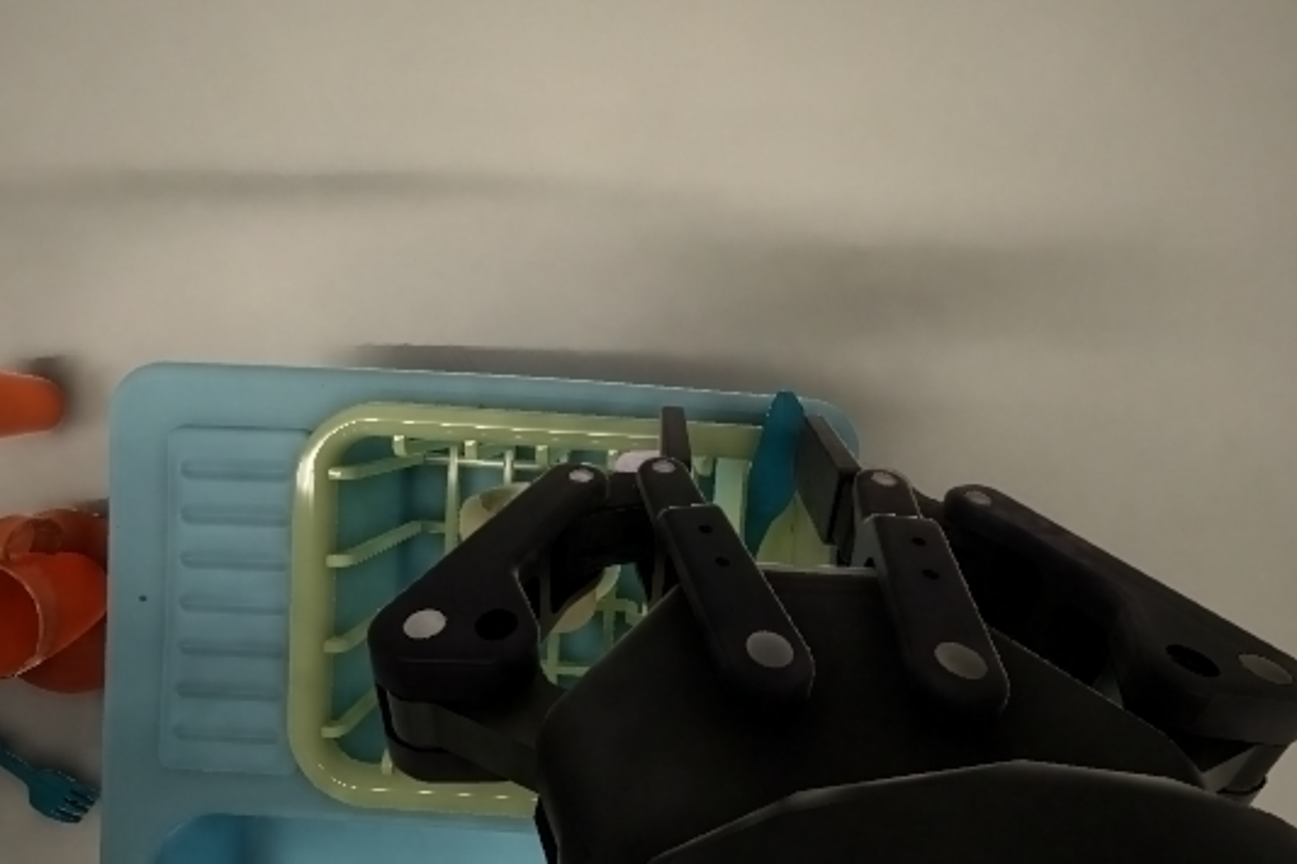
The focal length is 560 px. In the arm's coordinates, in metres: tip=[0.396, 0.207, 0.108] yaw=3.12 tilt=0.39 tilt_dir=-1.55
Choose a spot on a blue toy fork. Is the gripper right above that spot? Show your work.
Blue toy fork: pixel (47, 797)
Spot straight below the gripper: (729, 433)
Offset right in the image ≈ -0.344 m
Offset up in the image ≈ -0.222 m
Image right, in the arm's axes = (cos(yaw), sin(yaw)) = (cos(3.12), sin(3.12)) = (-1.000, 0.022)
Image up, in the arm's axes = (-sin(yaw), cos(yaw)) = (-0.022, -1.000)
Move = offset right × image right + offset up × image up = -0.344 × (-1.000, 0.022) + (-0.222) × (-0.022, -1.000) = (0.349, 0.214) m
Target = tip + move = (0.396, 0.207) + (0.349, 0.214) = (0.745, 0.421) m
Distance to move = √(0.349² + 0.214²) = 0.409 m
Lined up (within 0.02 m)? 0.409 ≥ 0.02, so no
